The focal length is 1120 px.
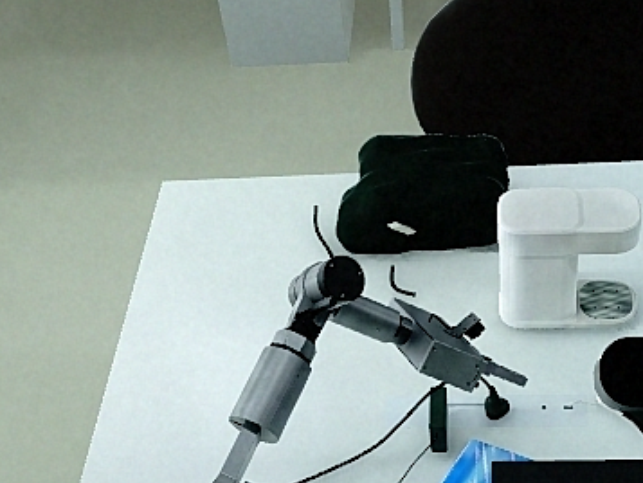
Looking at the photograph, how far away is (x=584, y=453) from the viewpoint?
60.44 inches

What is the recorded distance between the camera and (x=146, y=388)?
5.650 feet

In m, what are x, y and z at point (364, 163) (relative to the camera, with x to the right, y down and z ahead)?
(0.073, -0.132, 1.899)

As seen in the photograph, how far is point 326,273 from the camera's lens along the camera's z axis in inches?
49.05

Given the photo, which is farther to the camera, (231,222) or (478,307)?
(231,222)

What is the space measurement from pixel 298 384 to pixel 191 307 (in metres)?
0.642

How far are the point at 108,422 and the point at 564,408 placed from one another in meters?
0.673

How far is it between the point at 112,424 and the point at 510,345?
611 mm

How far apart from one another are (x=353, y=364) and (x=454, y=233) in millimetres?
288

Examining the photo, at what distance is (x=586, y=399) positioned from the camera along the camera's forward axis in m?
1.603

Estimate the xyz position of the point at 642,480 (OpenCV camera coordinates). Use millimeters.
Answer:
(231, 172, 795)

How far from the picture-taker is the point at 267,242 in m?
1.934

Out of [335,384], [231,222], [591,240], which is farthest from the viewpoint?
[231,222]

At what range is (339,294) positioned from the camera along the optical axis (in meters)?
1.246

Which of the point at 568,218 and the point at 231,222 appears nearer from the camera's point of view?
the point at 568,218

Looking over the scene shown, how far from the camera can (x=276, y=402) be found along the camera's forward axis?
1.207 metres

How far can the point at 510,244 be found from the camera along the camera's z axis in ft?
5.238
